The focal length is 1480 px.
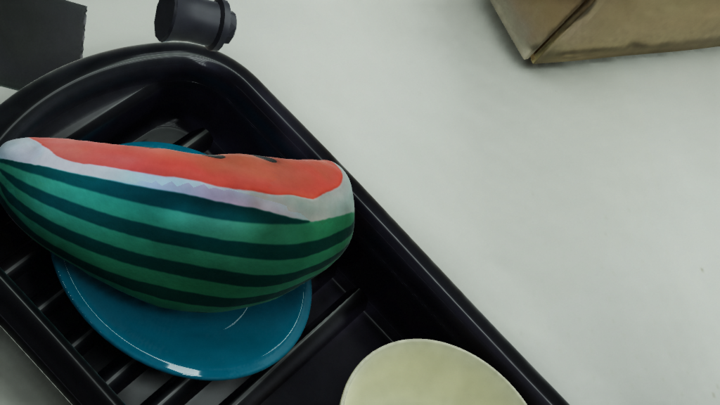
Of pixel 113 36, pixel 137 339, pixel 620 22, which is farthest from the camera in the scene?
pixel 620 22

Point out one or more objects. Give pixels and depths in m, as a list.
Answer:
- plush watermelon slice (76, 199): 0.470 m

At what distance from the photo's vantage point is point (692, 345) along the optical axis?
63.8 centimetres

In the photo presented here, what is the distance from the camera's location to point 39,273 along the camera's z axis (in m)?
0.502

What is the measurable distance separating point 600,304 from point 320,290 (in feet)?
0.448

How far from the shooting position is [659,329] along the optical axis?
0.634 meters

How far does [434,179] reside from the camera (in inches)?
24.39

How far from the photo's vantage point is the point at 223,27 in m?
0.289

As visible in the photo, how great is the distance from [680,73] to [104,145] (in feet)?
1.179

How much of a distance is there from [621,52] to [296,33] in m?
0.177

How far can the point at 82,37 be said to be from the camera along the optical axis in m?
0.571

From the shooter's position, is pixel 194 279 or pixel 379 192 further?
pixel 379 192

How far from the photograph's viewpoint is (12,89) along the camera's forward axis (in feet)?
1.777

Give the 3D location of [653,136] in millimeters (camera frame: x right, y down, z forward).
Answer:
(140, -31, 705)

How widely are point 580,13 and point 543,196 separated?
0.084 metres

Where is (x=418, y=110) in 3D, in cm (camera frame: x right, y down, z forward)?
(2.5, -3.9, 63.8)

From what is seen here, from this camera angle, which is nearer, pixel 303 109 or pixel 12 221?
pixel 12 221

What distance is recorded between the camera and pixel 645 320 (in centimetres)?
63.3
